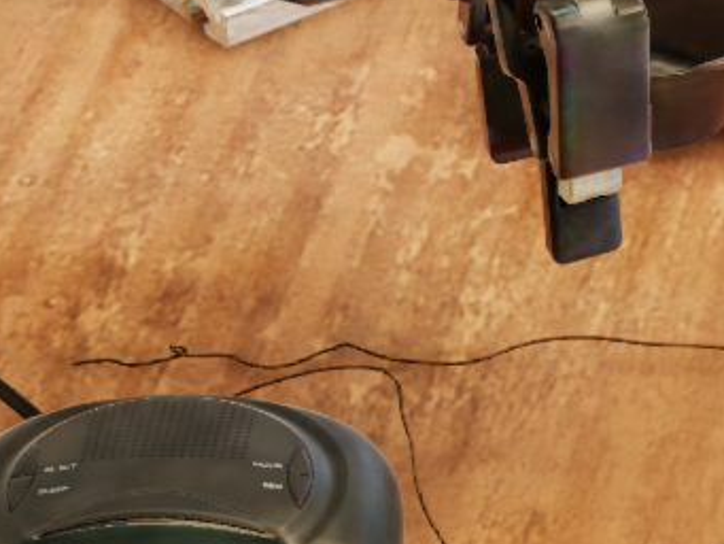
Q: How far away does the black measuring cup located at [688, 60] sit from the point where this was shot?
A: 5.7 feet
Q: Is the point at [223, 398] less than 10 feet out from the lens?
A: Yes
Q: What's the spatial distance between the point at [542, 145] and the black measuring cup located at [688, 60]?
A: 0.9 feet
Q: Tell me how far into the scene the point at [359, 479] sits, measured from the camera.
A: 4.8 feet
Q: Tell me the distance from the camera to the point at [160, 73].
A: 5.8 feet
